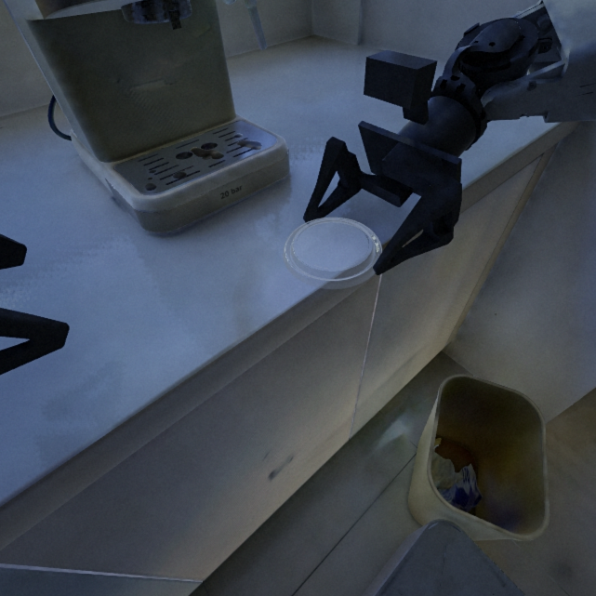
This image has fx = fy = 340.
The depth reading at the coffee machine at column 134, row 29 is 317 mm.
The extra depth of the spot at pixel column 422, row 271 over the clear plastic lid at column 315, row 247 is 214 mm.
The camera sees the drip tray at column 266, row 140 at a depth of 390 mm.
